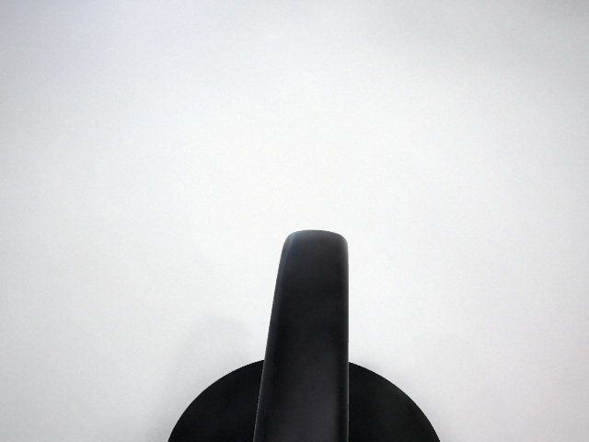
Q: How do the spot at (576, 235) and the spot at (381, 109) compare, which is closer to the camera?
A: The spot at (576, 235).
Q: Less than 54 cm between the lens and the spot at (173, 236)? Write 1 for yes and 0 for no.
A: 1
Q: How far is the spot at (186, 250) from the spot at (553, 186)?
A: Around 17.3 cm.
Q: Need the closer of the spot at (186, 250) and the spot at (553, 186) to the camera.
A: The spot at (186, 250).
Q: For this image, determine the depth of the spot at (514, 211).
A: Around 28.0 cm.
Q: Say how far the spot at (418, 204) is from the spot at (381, 109).
A: Around 10.0 cm.
